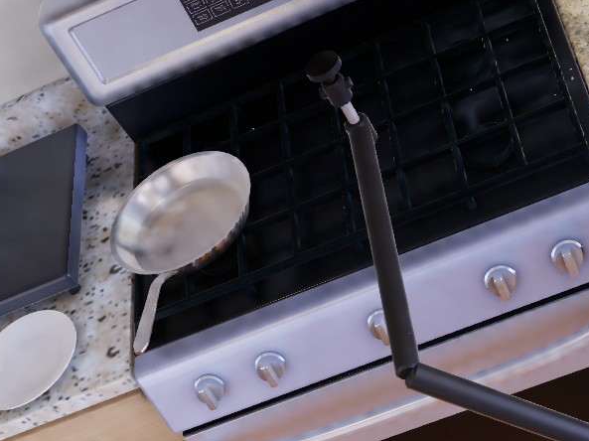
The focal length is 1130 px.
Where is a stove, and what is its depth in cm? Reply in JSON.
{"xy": [499, 139], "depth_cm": 163.6}
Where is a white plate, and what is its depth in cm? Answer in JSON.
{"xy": [19, 369], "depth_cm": 176.7}
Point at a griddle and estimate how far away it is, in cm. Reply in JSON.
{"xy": [42, 201], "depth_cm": 189.7}
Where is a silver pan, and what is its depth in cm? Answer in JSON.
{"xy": [207, 197], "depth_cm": 176.6}
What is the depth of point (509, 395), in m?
1.089
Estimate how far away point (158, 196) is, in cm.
178.8
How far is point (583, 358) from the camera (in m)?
1.745
